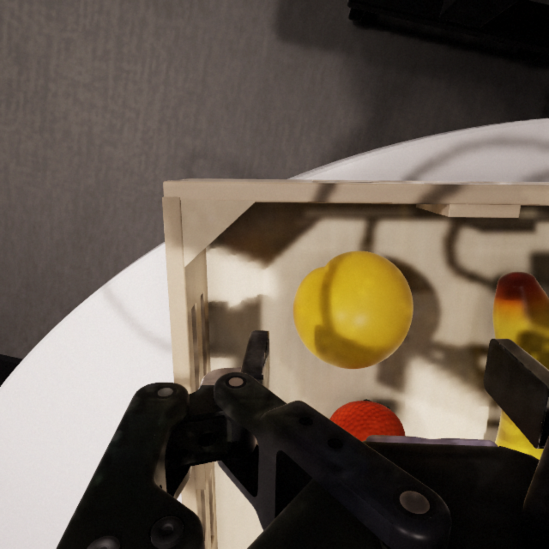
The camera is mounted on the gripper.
Question: What depth would a depth sensor at the camera report for the yellow round fruit located at 376,299?
[A] 54.7 centimetres [B] 26.5 centimetres [C] 38.1 centimetres [D] 18.4 centimetres
Answer: [D] 18.4 centimetres

Question: What depth would a depth sensor at the camera report for point 3,445?
[A] 28.0 centimetres [B] 55.5 centimetres
Answer: [A] 28.0 centimetres

Question: What depth would a depth sensor at the camera report for point 379,480?
[A] 2.1 centimetres [B] 7.2 centimetres [C] 13.5 centimetres [D] 3.9 centimetres
Answer: [B] 7.2 centimetres

Question: What depth would a depth sensor at the camera report for point 89,385?
[A] 26.5 centimetres [B] 52.1 centimetres [C] 102.6 centimetres
Answer: [A] 26.5 centimetres

Question: What depth would a depth sensor at the camera report for point 503,391?
[A] 14.2 centimetres [B] 7.3 centimetres
Answer: [A] 14.2 centimetres

Question: What depth would a depth sensor at the camera report for point 312,344?
[A] 7.6 centimetres [B] 12.3 centimetres [C] 19.8 centimetres
Answer: [C] 19.8 centimetres

